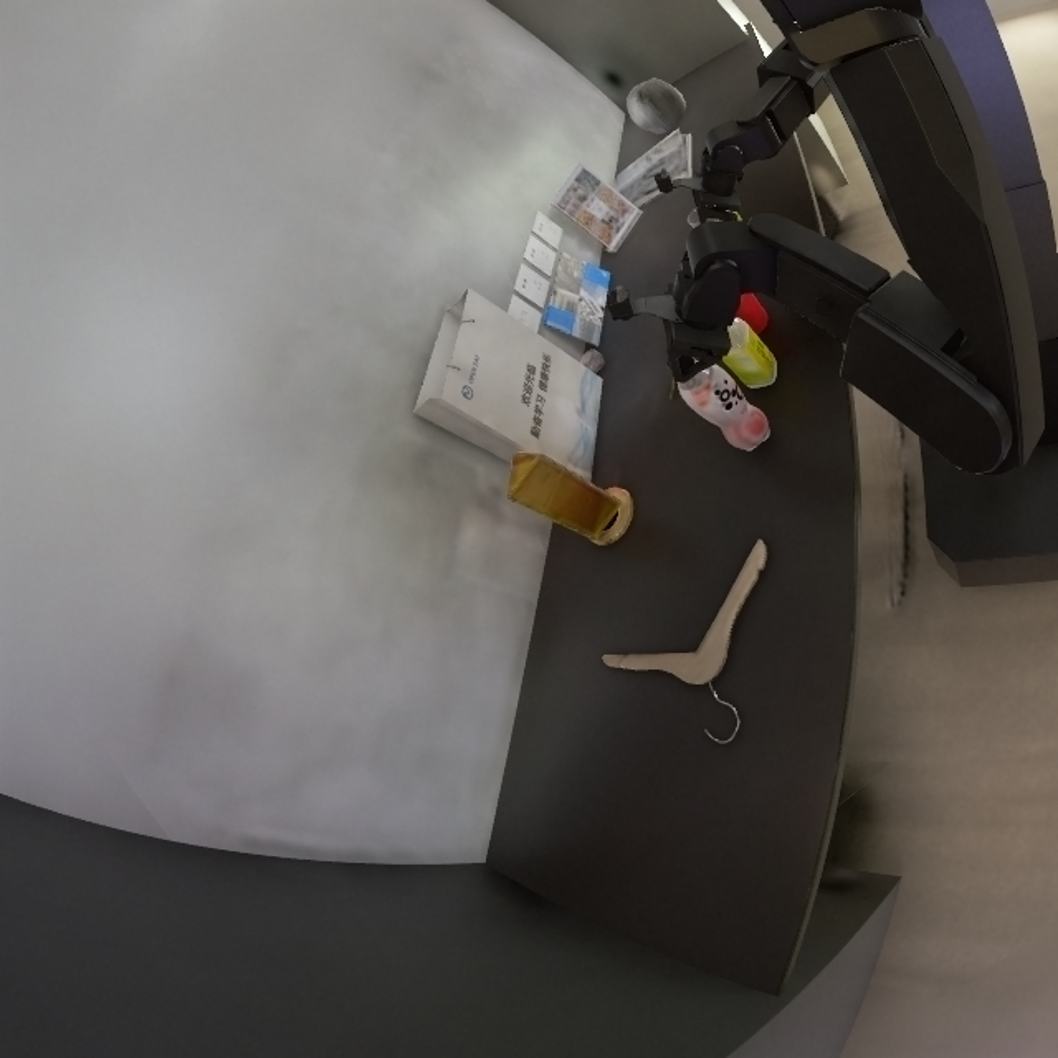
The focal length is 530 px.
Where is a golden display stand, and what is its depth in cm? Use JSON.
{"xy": [533, 485], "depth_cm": 80.0}
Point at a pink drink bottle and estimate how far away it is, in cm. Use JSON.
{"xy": [726, 394], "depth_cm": 62.7}
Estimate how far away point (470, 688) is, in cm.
88.8
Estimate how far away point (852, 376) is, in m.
0.391
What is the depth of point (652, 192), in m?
1.184
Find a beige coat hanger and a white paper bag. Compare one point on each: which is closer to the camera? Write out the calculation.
Beige coat hanger: pixel (719, 638), depth ≈ 67.2 cm
White paper bag: pixel (480, 351), depth ≈ 86.9 cm
Depths: 67.2 < 86.9
Closer: beige coat hanger
